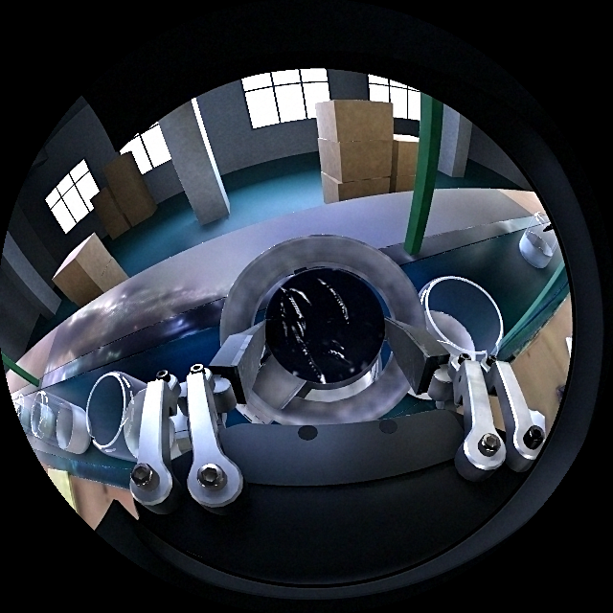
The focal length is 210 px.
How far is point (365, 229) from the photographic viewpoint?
2.282ft

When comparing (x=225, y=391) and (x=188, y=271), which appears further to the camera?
(x=188, y=271)

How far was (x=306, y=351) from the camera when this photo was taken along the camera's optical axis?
11.8cm

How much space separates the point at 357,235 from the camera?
0.678 meters

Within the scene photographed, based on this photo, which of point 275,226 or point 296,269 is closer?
point 296,269

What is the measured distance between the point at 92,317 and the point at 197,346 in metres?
0.755

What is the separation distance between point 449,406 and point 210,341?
1.759 feet

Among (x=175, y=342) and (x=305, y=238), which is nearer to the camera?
(x=305, y=238)

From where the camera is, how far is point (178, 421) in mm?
62

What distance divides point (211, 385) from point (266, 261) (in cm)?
10.3

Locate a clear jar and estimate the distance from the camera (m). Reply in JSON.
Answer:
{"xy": [530, 244], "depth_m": 0.480}

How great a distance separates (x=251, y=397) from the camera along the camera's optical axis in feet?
0.355

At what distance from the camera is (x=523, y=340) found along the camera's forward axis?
10.18 inches

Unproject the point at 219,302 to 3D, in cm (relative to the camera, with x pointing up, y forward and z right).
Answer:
(1.2, 57.5, -24.8)

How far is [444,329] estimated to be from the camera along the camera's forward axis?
393 millimetres

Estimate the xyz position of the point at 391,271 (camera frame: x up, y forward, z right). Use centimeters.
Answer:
(2.5, 14.2, 6.0)

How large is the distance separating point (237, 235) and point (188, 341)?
0.469 m

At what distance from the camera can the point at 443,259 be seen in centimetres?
57.7
